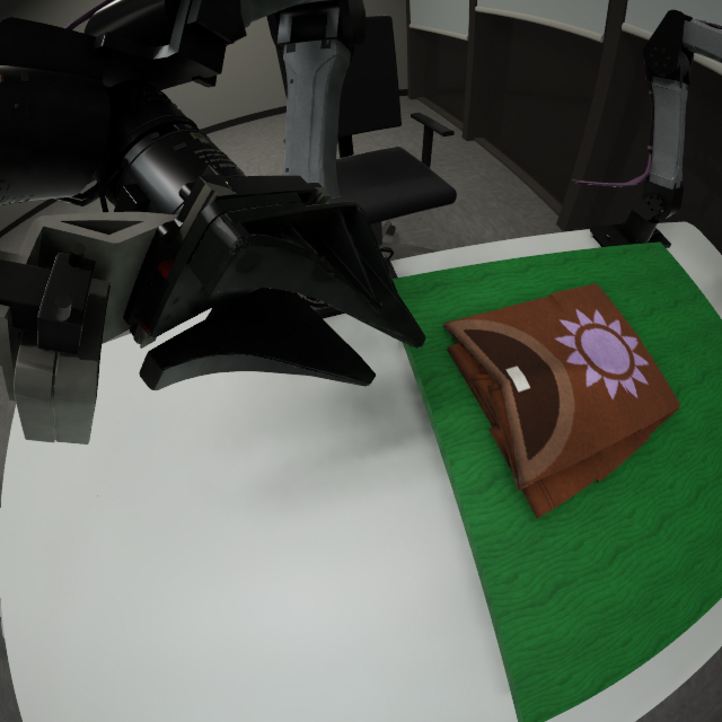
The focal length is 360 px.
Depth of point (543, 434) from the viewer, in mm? Roughly 257 mm from the viewpoint.
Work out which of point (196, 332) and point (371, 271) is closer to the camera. Point (196, 332) is in front.
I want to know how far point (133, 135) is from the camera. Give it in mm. Roughly 112 mm from the viewpoint.
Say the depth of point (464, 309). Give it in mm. It's 362 mm away.
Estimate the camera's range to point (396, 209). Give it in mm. I'd say 1077 mm.
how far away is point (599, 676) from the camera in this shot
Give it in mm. It's 159 mm away.
